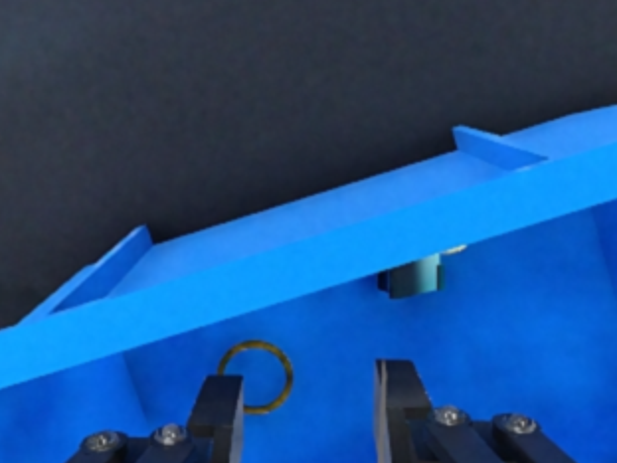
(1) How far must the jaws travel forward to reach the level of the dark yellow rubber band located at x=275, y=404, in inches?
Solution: 1.9 inches along the approach axis.
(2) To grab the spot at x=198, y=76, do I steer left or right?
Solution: It's left for the spot at x=198, y=76.
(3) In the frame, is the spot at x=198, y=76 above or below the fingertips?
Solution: In the frame, the spot at x=198, y=76 is above the fingertips.
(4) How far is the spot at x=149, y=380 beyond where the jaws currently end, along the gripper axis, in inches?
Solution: Looks like 2.0 inches.
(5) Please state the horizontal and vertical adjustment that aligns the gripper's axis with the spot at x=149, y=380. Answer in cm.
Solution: Move the gripper 4.3 centimeters left and 1.8 centimeters down.
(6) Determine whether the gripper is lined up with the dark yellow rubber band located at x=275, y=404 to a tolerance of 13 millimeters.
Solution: Nope.
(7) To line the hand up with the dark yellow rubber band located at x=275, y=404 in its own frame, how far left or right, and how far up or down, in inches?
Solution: Move 0.3 inches left and 0.9 inches down.
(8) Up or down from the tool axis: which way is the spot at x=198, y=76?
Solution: You'd move up.
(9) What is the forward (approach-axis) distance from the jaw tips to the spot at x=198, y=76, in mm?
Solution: 56 millimeters forward.
